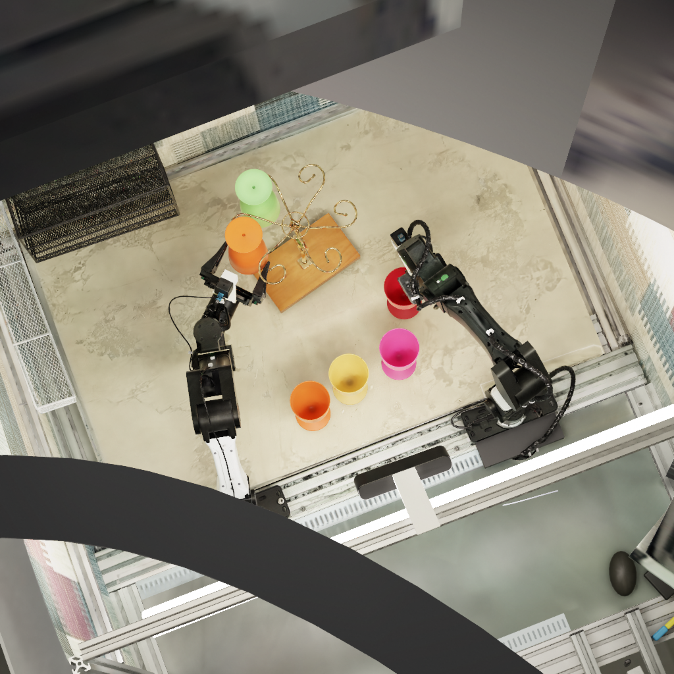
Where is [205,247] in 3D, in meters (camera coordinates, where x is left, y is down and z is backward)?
(0.288, -0.195, -4.268)

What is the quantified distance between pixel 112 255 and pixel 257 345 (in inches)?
14.79

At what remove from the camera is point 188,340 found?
4.23 m

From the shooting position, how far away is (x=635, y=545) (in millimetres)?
4114

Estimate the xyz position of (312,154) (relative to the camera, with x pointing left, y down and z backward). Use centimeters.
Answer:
(5.3, -40.2, -430.5)

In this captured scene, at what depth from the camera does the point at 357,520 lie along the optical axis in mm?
4139

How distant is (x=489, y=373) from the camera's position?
4.20m

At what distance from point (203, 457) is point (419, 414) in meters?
0.47

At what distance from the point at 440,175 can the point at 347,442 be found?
62.5 cm

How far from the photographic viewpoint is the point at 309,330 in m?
4.22

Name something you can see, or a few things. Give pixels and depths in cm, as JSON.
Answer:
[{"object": "white wire basket", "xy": [63, 402], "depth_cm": 382.4}, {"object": "green wine glass", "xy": [262, 195], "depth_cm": 393.6}, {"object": "orange wine glass", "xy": [251, 247], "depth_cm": 391.5}, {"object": "black mesh shelf organizer", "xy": [30, 232], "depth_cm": 411.5}, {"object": "yellow wine glass", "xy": [351, 372], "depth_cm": 412.6}, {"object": "wine glass rack", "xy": [292, 268], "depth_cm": 423.1}]

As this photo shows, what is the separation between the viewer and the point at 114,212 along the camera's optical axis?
4.21m

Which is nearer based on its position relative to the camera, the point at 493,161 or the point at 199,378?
the point at 199,378

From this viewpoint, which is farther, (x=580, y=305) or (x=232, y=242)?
(x=580, y=305)

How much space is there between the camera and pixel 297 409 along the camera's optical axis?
4.10 metres

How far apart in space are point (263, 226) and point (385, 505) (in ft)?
2.11

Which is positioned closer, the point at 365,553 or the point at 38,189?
the point at 365,553

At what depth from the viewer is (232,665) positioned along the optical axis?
408.5 centimetres
